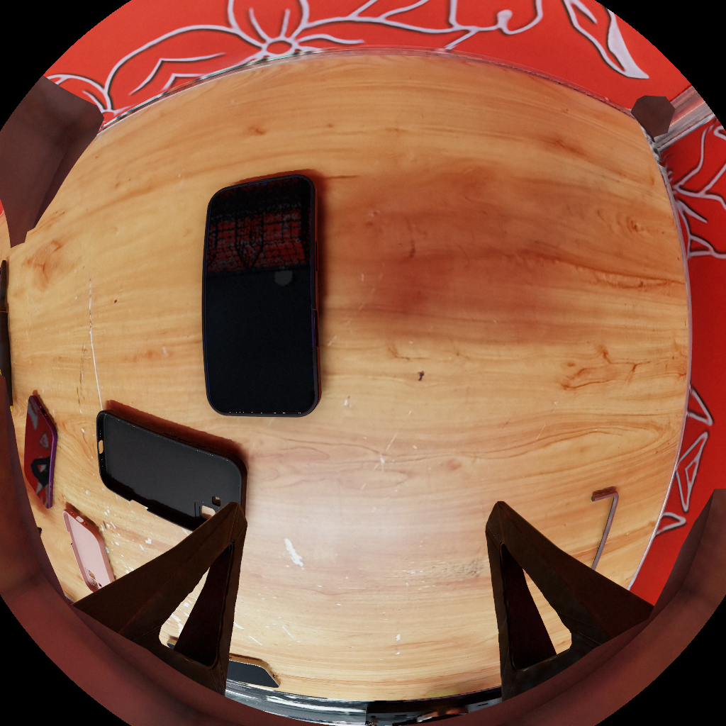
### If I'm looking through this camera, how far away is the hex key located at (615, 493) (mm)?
169mm

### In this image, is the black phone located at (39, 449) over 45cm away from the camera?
nope

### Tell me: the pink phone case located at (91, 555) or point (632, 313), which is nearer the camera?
point (632, 313)

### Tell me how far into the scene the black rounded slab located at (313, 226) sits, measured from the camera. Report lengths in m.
0.158m

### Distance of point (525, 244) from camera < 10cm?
nope

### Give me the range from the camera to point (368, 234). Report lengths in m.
0.170m

